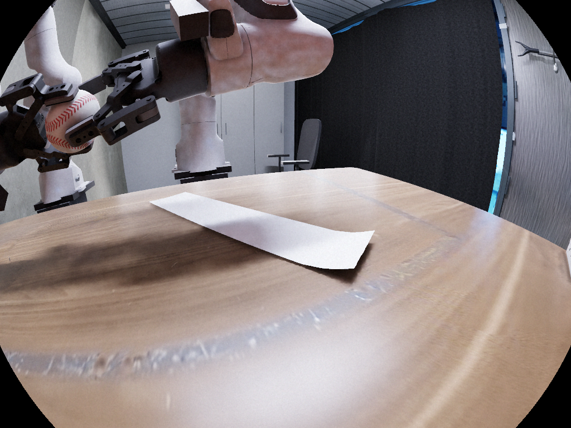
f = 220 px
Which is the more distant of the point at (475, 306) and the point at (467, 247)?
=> the point at (467, 247)
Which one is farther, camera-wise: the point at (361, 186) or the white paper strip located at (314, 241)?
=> the point at (361, 186)
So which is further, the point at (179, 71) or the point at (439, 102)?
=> the point at (439, 102)
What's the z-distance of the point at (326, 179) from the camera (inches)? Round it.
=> 20 inches
